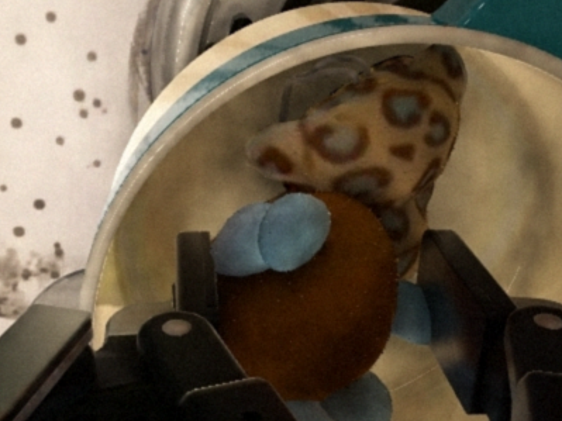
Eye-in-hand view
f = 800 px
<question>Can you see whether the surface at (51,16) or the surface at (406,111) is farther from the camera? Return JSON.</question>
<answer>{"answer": "surface at (51,16)"}</answer>
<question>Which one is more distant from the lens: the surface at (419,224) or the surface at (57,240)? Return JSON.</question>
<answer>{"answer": "surface at (57,240)"}</answer>
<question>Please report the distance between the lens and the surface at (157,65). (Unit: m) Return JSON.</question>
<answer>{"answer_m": 0.207}</answer>
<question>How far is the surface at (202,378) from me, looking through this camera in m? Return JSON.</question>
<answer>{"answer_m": 0.109}</answer>
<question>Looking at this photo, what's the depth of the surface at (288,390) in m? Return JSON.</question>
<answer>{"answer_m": 0.156}</answer>
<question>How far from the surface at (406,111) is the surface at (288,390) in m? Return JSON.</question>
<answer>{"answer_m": 0.062}</answer>
